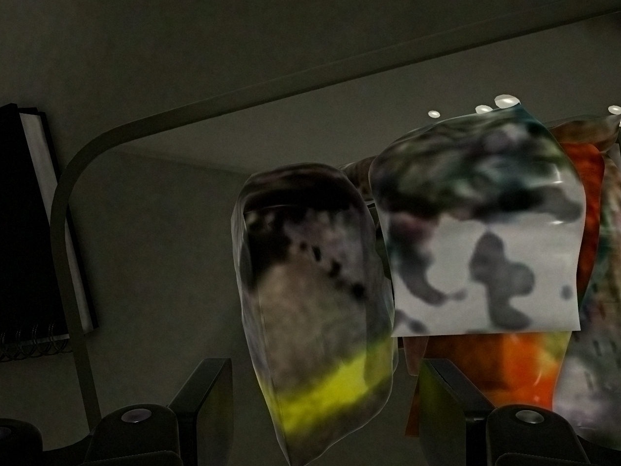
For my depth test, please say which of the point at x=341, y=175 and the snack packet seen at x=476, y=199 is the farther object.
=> the point at x=341, y=175
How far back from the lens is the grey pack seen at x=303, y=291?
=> 127 millimetres
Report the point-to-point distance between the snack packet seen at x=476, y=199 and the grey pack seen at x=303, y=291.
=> 49 millimetres
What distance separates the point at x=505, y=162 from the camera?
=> 111 millimetres
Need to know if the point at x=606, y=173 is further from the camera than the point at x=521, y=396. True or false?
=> true
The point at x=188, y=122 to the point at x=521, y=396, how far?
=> 106 millimetres
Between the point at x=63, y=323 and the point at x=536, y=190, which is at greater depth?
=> the point at x=63, y=323
